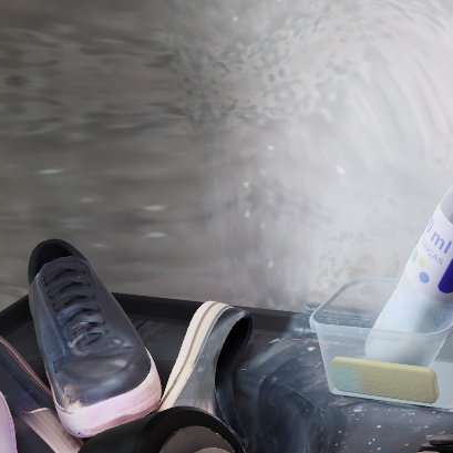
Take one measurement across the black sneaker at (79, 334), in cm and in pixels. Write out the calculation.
Real size ~ 8.6 cm
Opposite edges: (40, 348), (128, 318)
Size in the image = sqrt((128 - 40)**2 + (348 - 318)**2) = 93 px
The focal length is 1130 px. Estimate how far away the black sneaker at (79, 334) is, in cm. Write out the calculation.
Depth = focal length * real size / size in the image = 1130 * 8.6 / 93 = 104.5 cm
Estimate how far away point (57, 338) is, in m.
1.05
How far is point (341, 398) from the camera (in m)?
1.00
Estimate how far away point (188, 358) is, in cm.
103.7
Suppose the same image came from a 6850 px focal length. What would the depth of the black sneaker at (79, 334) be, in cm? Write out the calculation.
Depth = focal length * real size / size in the image = 6850 * 8.6 / 93 = 633.4 cm
